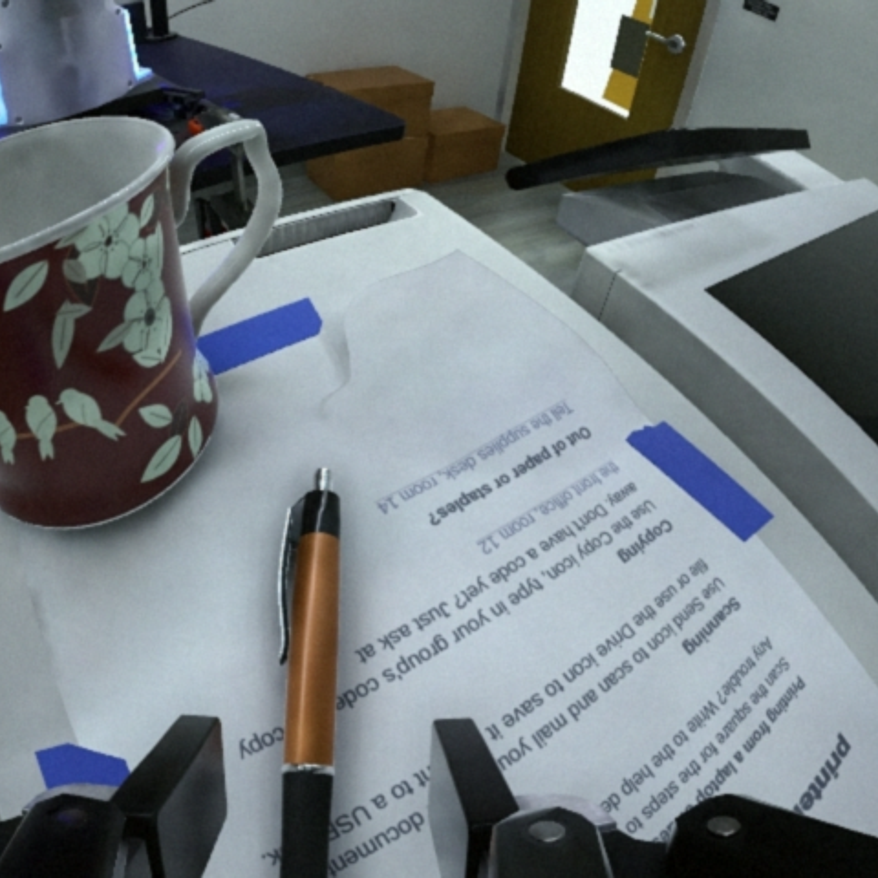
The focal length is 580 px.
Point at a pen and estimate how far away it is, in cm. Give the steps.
Pixel: (319, 584)
Endpoints: (287, 672), (338, 673)
Span in the image = √((338 - 287)² + (673 - 672)²) = 51 px
Physical span ≈ 1.2 cm
Depth = focal length · physical span / span in the image = 580 · 1.2 / 51 = 13.6 cm
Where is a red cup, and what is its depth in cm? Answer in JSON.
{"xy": [13, 317], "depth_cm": 10.8}
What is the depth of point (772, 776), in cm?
11.5
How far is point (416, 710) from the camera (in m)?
0.134
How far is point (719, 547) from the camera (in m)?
0.165
